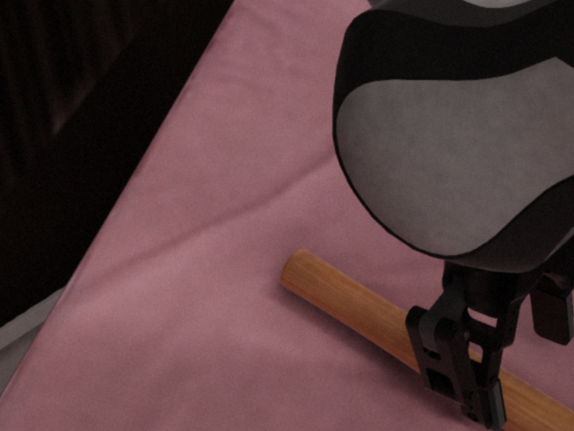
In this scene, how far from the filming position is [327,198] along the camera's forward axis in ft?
2.599

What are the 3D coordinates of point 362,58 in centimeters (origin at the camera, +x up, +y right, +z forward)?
(4.9, 2.4, 36.8)

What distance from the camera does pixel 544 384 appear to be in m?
0.697

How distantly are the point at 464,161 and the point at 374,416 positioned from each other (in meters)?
0.363

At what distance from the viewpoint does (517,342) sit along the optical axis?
0.717 metres

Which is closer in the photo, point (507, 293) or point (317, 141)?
point (507, 293)

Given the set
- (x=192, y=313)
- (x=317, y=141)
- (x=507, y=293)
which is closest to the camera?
(x=507, y=293)

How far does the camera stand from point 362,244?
2.516 ft

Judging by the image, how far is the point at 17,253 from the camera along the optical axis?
1.466m

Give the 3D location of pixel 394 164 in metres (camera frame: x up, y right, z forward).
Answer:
(0.016, 0.033, 0.365)

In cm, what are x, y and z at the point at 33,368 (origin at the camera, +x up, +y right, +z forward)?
(-9.3, -15.4, 70.6)

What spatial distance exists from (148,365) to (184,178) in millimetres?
152

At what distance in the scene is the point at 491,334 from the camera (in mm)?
584

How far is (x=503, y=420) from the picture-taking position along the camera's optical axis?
62.2cm

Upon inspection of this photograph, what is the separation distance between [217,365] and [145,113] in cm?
80.3

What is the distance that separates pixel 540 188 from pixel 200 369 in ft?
1.312

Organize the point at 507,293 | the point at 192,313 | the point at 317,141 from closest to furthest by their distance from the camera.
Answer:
1. the point at 507,293
2. the point at 192,313
3. the point at 317,141

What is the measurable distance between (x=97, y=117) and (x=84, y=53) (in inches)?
4.11

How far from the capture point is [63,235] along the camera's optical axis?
1505mm

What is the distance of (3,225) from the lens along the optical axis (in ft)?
4.645

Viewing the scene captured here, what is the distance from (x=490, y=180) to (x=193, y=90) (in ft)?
1.764
